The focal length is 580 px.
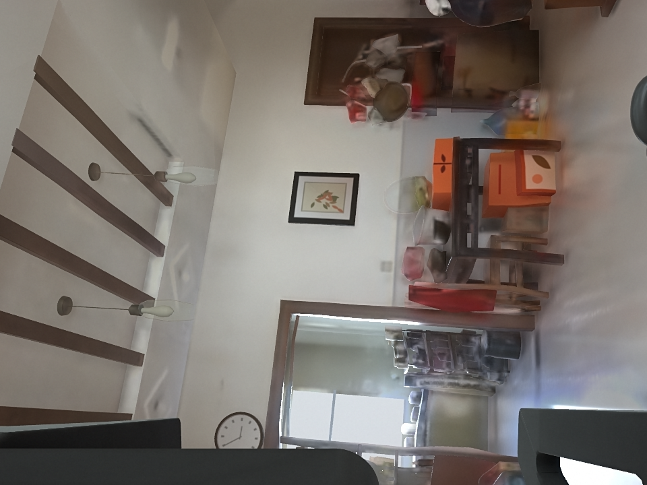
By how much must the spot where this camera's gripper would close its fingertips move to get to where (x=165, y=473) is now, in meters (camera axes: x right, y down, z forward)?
(-0.027, -0.023, -0.080)

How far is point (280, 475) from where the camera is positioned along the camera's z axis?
71 millimetres

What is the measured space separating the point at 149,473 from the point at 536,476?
0.324 feet

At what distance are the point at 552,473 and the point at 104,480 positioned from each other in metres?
0.10

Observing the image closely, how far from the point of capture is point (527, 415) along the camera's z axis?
14.2 centimetres

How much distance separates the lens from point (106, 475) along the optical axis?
73 millimetres

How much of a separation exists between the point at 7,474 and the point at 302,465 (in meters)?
0.04

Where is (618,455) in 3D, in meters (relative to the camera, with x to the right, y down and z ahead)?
(0.051, 0.037, 0.098)

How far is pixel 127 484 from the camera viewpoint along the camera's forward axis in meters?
0.07

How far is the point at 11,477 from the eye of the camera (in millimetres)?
74

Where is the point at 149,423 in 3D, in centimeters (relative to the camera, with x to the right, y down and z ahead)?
(-3.9, 4.1, 13.2)

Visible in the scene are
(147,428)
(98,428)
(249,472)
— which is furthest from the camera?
(147,428)

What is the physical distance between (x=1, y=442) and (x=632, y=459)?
0.316 ft

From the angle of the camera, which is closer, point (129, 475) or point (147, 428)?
point (129, 475)

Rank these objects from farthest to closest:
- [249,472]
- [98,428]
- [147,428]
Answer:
[147,428], [98,428], [249,472]

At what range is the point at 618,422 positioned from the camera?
0.321 feet

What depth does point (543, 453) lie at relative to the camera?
0.442 feet

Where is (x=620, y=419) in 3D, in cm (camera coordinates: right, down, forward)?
(5.1, 3.0, 9.7)

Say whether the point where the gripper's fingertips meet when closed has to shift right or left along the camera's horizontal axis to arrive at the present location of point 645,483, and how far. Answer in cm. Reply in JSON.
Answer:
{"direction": "right", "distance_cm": 4.4}

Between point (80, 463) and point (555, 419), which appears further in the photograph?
point (555, 419)

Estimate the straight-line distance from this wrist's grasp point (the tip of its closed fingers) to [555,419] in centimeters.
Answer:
5.4

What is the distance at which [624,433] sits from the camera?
96 millimetres

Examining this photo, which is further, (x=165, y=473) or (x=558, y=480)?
(x=558, y=480)

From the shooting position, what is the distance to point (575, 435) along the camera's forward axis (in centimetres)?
11.5

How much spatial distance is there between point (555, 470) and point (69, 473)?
4.29 inches

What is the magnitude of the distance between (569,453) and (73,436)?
95mm
